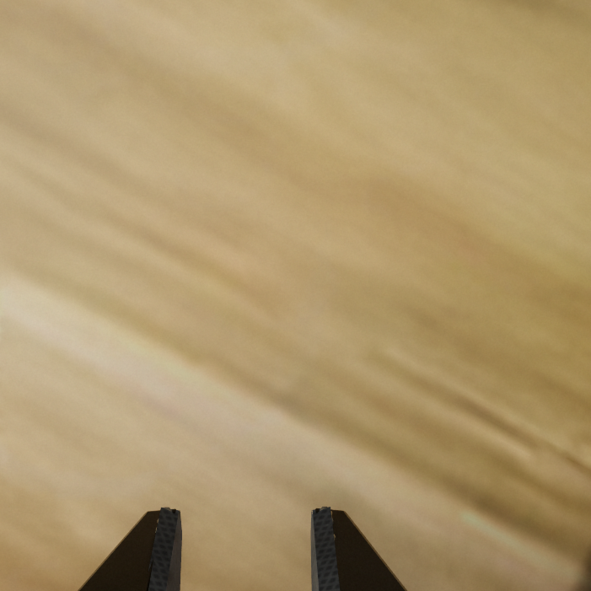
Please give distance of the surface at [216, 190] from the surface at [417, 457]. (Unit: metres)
about 0.057 m
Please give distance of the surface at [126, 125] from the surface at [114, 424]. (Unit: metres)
about 0.051 m
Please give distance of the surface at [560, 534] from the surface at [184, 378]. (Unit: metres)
about 0.070 m
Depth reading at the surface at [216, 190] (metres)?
about 0.171 m
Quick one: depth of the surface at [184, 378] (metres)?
about 0.174 m
